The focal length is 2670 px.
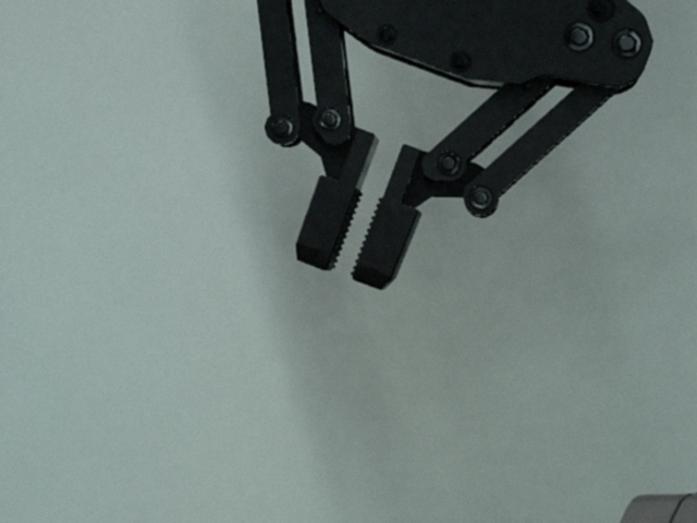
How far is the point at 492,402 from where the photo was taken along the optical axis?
2.070 ft

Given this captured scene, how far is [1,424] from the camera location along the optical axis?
2.000ft

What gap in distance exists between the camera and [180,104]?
657 millimetres

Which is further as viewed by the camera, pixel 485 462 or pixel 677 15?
pixel 677 15

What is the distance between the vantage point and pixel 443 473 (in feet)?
2.035

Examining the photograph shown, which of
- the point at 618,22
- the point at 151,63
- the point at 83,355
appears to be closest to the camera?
the point at 618,22

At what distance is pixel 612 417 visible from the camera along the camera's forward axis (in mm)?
634

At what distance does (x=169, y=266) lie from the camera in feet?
2.084

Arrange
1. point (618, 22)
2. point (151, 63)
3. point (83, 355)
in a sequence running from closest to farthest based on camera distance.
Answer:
point (618, 22) → point (83, 355) → point (151, 63)

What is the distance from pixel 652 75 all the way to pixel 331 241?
148 millimetres

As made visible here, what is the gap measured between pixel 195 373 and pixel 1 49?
9.9cm

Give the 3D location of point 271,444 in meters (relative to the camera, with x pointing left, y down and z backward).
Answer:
(0.018, 0.042, -0.617)

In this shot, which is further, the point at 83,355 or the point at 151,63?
the point at 151,63

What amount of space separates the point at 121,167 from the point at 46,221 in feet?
0.078

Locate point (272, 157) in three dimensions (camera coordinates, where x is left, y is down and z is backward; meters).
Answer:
(0.019, -0.025, -0.654)

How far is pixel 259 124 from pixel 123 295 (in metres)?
0.059

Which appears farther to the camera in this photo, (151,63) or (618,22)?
(151,63)

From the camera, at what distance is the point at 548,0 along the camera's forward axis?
560 millimetres

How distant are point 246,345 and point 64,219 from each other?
0.054 meters

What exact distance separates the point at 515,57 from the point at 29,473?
148 mm

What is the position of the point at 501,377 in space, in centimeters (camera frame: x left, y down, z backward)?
(-3.6, 2.8, -63.4)

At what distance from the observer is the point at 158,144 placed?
0.651 meters

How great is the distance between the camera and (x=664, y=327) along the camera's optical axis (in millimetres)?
647
